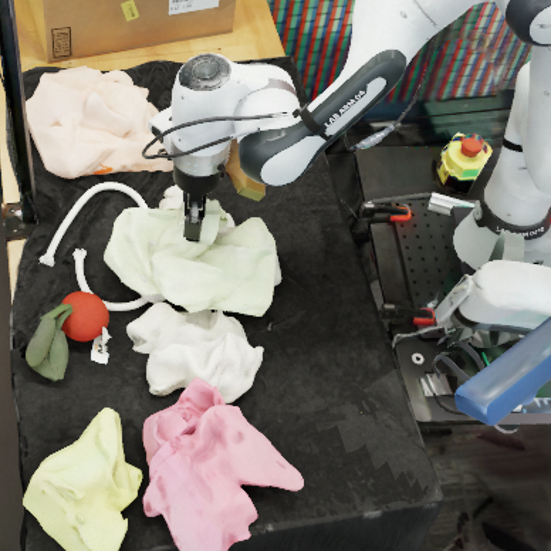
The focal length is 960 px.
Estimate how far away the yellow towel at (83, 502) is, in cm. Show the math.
Physical span ≈ 14.6 cm
Opposite edges: (48, 533), (128, 464)
Span in pixels = √((128 - 48)² + (533 - 464)²) = 106 px
Distance = focal length × physical span / span in pixels = 960 × 14.6 / 106 = 132.2 cm
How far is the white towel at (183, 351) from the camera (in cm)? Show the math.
Physical span ≈ 20.5 cm
Opposite edges: (133, 345), (261, 362)
Span in pixels = √((261 - 133)² + (362 - 345)²) = 129 px
Distance = focal length × physical span / span in pixels = 960 × 20.5 / 129 = 152.6 cm
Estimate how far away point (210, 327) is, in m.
1.539
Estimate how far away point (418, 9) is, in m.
1.194
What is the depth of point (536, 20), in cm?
116.6
